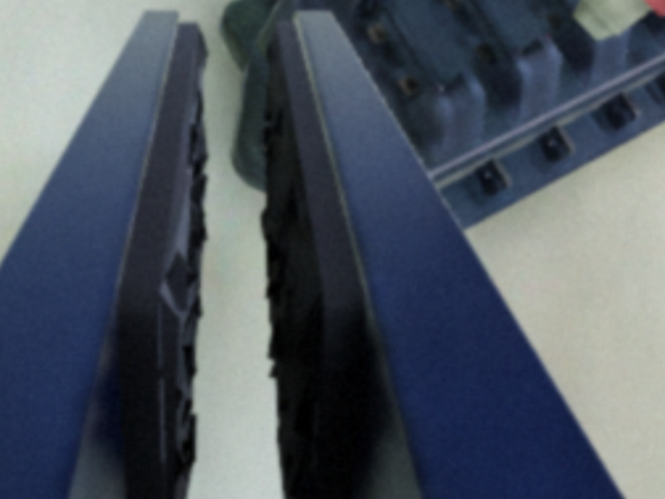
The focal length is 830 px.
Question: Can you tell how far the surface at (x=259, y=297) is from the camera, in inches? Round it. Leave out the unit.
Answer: 5

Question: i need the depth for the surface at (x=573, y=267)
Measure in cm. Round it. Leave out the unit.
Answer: 15

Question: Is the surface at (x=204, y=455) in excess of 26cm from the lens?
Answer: no

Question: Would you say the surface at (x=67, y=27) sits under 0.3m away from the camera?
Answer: yes

